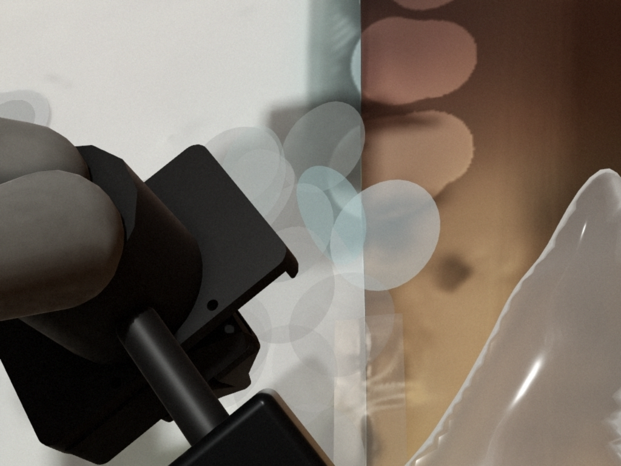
**Question:** How far is point (191,290) from where the picture was taken? Round it.
**Answer:** Roughly 27 centimeters

**Question:** What distance separates the translucent disc at (413,224) from the camera? Round it.
**Answer:** Roughly 44 centimeters

**Question:** Estimate the distance from the camera to point (140,273). Round it.
**Answer:** Roughly 25 centimeters

**Question:** Tell me by how much point (179,219) is farther from the camera than point (94,201). Round it.
**Answer:** Roughly 7 centimeters

**Question:** Camera-to-point (155,217) range? Round it.
**Answer:** Roughly 25 centimeters

**Question:** depth from camera for point (133,250)
Round it.
**Answer:** Roughly 24 centimeters

**Question:** Kindly provide the distance between point (140,273) and the translucent disc at (413,224). Round it.
**Answer:** Roughly 22 centimeters

